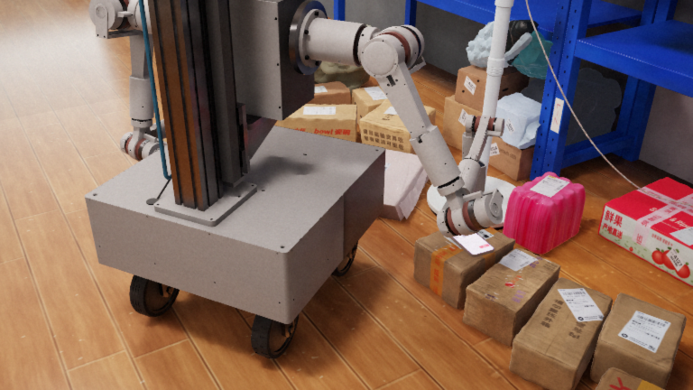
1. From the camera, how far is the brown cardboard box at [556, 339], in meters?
1.59
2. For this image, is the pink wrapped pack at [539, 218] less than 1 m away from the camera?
no
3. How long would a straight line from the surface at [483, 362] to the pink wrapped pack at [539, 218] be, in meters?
0.55
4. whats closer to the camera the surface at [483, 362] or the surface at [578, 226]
surface at [483, 362]
